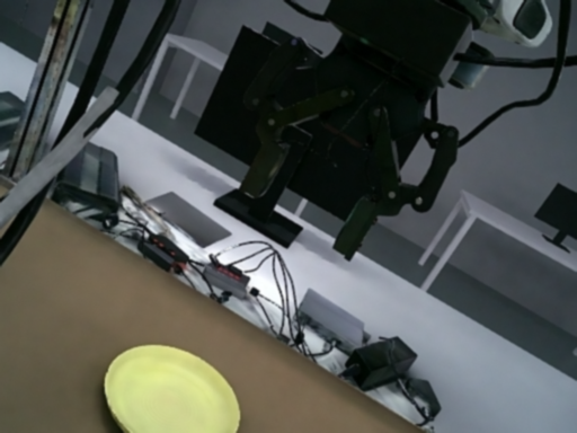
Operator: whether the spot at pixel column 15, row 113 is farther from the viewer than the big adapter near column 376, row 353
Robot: Yes.
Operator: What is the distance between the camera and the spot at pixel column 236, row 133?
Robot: 1413 mm.
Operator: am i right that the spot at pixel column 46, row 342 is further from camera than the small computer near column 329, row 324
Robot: No.
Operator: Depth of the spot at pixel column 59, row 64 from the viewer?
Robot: 902 mm.
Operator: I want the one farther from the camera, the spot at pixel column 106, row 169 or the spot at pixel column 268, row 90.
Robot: The spot at pixel column 106, row 169.
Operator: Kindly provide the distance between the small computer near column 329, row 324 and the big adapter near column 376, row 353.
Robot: 113 mm.
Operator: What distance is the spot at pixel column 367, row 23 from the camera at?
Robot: 301 mm.
